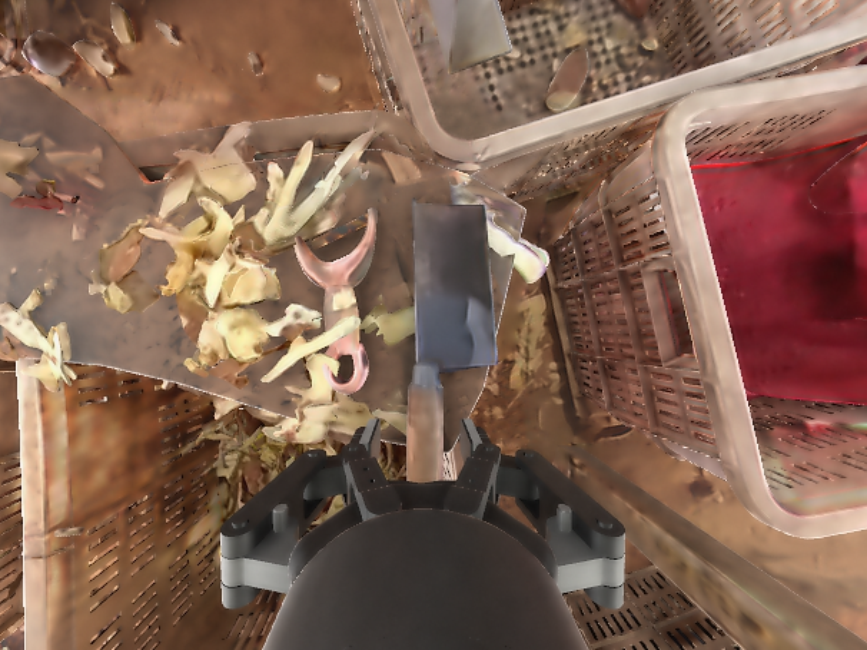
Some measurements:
* **range to the cutting board seen at column 12, row 256 from gripper tips:** 34 cm.
* **sideways offset of the cleaver seen at column 444, row 307 from fingertips:** 2 cm to the right.
* **three-part TCP move to the peels seen at column 213, row 278:** 15 cm to the left, 10 cm up, 3 cm forward.
* **distance from fingertips to the peel crate seen at column 66, row 501:** 32 cm.
* **gripper lateral delta to the surface at column 365, row 241:** 4 cm to the left.
* **the cleaver seen at column 444, row 307 along-axis distance ahead of gripper:** 4 cm.
